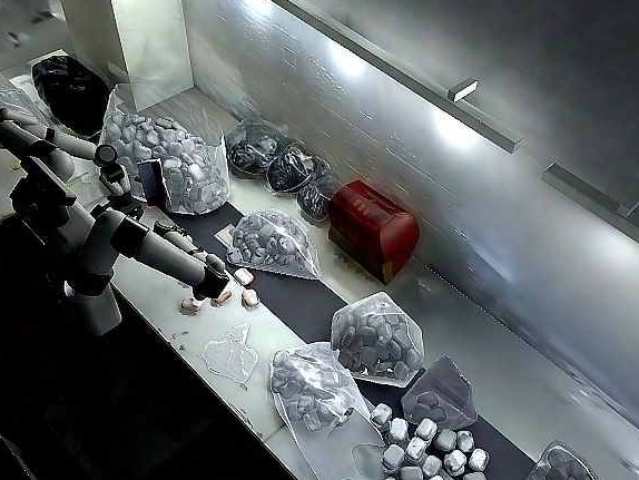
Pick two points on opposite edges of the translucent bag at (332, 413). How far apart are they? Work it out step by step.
True span ≈ 22.5 cm
Endpoints: (291, 434), (362, 398)
Apparent span = √((362 − 291)² + (434 − 398)²) = 80 px
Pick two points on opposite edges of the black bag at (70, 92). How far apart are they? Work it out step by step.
True span ≈ 23.5 cm
Endpoints: (53, 114), (90, 70)
Apparent span = √((90 − 53)² + (114 − 70)²) = 57 px
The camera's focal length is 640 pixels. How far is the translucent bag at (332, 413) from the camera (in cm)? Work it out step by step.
Distance = focal length × true span / apparent span = 640 × 22.5 / 80 = 180.0 cm
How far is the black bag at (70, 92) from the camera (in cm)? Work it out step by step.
Distance = focal length × true span / apparent span = 640 × 23.5 / 57 = 263.9 cm
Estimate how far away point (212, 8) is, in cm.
232.3
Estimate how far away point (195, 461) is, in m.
2.48
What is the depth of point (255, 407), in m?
1.84
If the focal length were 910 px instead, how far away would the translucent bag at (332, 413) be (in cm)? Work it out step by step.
Distance = focal length × true span / apparent span = 910 × 22.5 / 80 = 255.9 cm
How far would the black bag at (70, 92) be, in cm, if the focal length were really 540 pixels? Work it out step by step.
Distance = focal length × true span / apparent span = 540 × 23.5 / 57 = 222.6 cm
